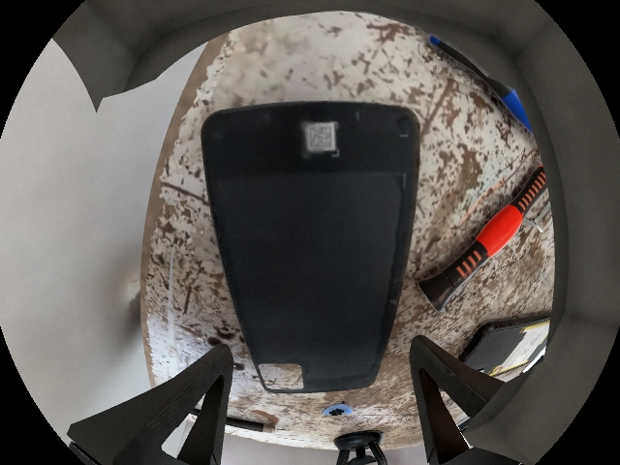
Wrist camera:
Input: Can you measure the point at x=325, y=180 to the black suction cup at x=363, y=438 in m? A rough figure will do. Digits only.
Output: 0.25
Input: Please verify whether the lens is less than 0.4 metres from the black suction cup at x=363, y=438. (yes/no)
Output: yes
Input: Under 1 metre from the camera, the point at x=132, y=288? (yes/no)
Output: yes
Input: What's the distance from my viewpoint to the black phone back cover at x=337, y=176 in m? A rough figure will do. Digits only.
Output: 0.07
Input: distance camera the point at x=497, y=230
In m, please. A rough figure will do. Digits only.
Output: 0.07
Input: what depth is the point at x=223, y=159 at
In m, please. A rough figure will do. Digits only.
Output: 0.06
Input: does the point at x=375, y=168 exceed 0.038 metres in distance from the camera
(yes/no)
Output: yes
